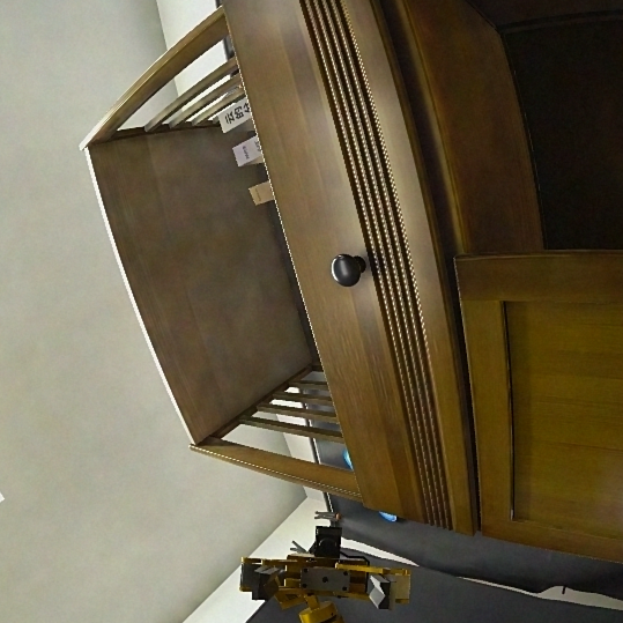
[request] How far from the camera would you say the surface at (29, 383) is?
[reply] 134 centimetres
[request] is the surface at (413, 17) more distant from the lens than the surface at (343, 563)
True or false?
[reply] false
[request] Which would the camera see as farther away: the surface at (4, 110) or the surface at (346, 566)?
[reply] the surface at (4, 110)
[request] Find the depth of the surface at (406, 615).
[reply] 80 centimetres
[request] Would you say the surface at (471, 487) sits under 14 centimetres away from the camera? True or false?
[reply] false
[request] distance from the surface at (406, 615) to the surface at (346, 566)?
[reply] 71 centimetres
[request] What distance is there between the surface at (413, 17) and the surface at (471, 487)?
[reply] 39 centimetres
